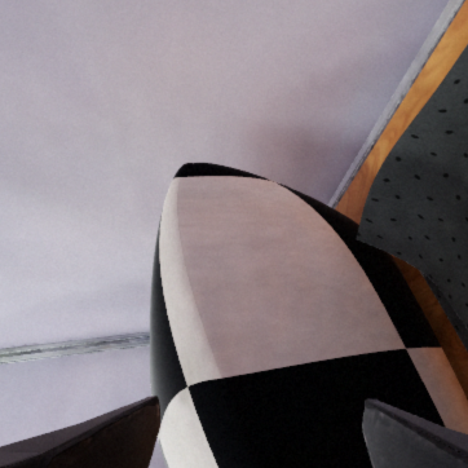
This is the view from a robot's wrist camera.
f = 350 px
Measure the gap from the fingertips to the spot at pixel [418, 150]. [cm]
16.1 cm
